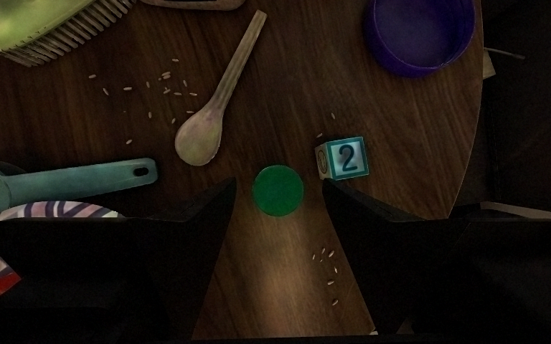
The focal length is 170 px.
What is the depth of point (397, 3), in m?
0.161
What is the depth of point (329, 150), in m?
0.128
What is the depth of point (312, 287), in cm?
15.8
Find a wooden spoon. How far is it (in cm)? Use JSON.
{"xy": [190, 148], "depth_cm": 15.0}
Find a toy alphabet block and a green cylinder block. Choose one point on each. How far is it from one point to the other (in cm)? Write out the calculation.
Toy alphabet block: pixel (338, 161), depth ≈ 12.8 cm
Green cylinder block: pixel (280, 200), depth ≈ 9.6 cm
Gap in the image plane ≈ 5.1 cm
Depth gap = 12.8 - 9.6 = 3.2 cm
Total distance = √(gap in the image plane² + depth gap²) = √(5.1² + 3.2²) = 6.0 cm
